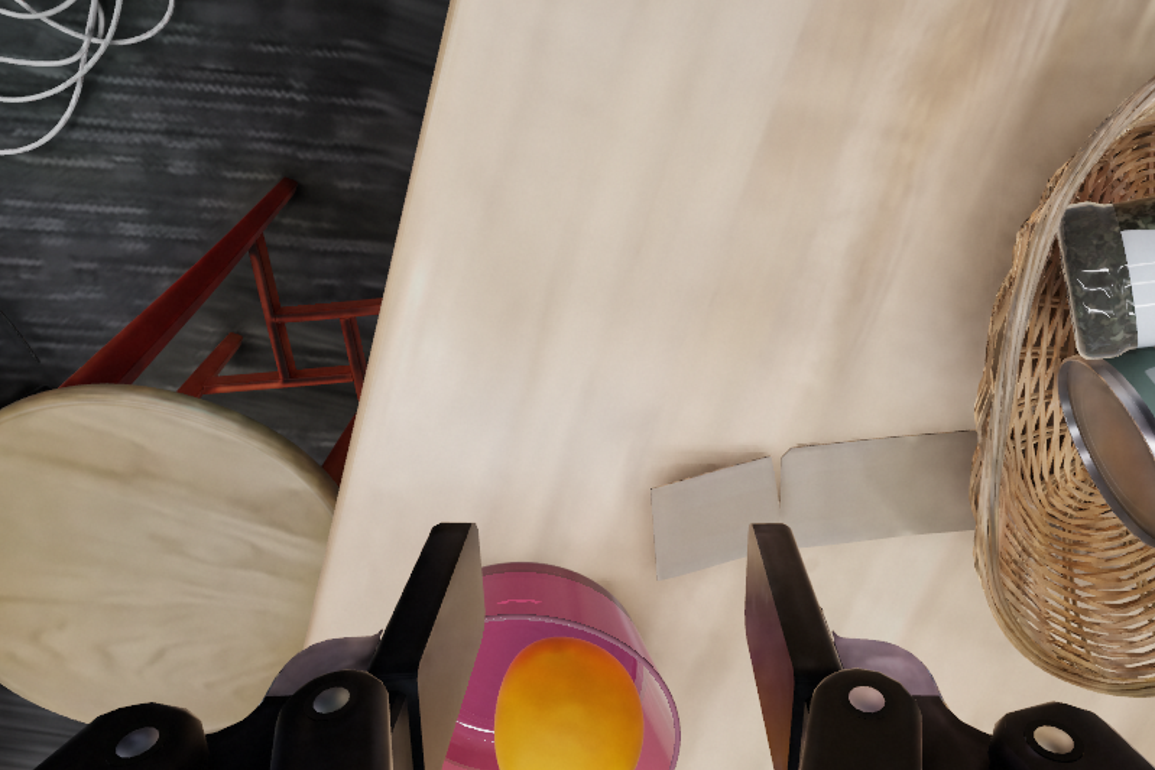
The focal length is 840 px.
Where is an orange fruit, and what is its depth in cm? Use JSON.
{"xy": [597, 727], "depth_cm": 29.6}
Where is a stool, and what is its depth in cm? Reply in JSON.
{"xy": [223, 519], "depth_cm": 65.8}
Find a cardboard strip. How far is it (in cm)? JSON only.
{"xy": [850, 507], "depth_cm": 32.7}
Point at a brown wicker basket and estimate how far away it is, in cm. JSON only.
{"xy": [1003, 559], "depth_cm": 30.4}
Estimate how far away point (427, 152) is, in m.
0.265
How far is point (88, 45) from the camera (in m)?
1.126
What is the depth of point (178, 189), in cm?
124.1
